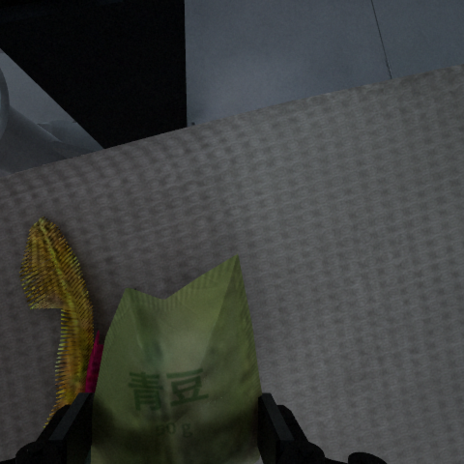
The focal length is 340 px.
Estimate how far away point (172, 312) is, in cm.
13.9
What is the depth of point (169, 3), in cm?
23.7
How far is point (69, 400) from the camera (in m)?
0.21
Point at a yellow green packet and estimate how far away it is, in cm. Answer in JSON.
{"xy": [169, 366], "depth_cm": 12.9}
